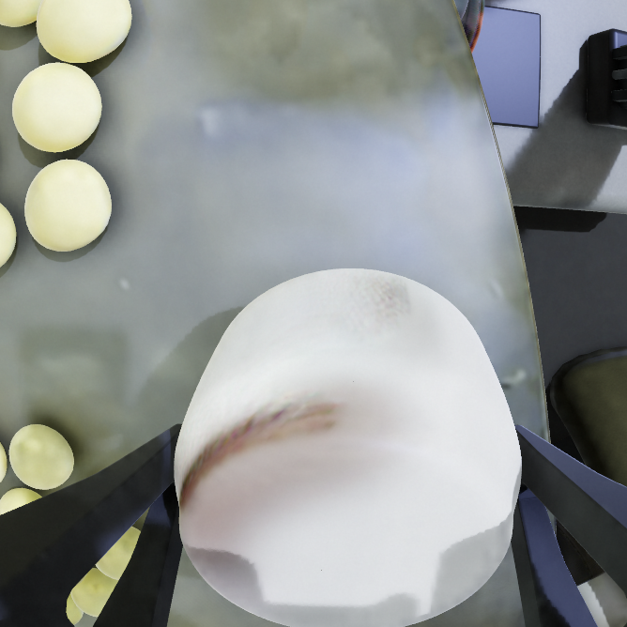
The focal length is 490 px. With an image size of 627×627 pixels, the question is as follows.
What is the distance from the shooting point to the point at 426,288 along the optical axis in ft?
0.376

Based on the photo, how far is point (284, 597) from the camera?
0.292ft

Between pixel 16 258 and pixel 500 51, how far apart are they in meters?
0.750

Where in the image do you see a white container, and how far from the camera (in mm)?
[374,524], 77 mm

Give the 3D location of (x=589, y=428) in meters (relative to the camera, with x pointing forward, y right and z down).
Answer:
(0.904, 0.582, 0.252)

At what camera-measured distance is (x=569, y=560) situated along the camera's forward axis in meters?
0.893

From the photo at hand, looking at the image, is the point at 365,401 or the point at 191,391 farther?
the point at 191,391

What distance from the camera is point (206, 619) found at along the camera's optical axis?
0.257 meters

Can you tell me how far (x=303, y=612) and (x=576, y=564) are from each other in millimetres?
1095

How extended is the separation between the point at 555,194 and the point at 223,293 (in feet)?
2.449

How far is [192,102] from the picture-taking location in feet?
0.505

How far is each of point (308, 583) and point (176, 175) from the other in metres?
0.136

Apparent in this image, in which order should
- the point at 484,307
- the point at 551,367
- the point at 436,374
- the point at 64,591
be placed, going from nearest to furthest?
the point at 64,591, the point at 436,374, the point at 484,307, the point at 551,367

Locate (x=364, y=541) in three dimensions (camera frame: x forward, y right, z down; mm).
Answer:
(79, 9, 40)

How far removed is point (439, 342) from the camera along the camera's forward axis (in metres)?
0.090

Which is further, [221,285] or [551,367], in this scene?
[551,367]

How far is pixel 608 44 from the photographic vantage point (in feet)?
1.899

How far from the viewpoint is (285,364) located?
8.3cm
